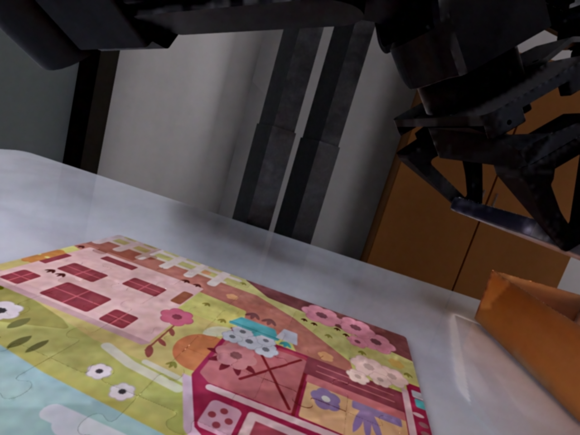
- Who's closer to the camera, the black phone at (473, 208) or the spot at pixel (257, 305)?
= black phone at (473, 208)
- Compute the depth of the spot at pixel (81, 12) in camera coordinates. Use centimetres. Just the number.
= 24.6
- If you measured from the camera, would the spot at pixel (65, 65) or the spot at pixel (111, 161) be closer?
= spot at pixel (65, 65)
